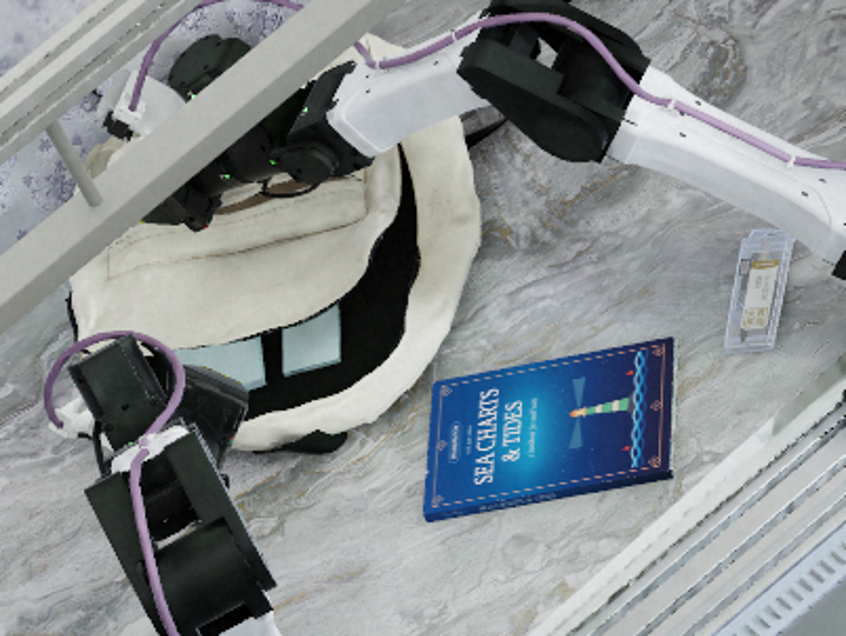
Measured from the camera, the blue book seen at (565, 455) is 4.13 m away.
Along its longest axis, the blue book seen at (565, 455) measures 0.21 m.
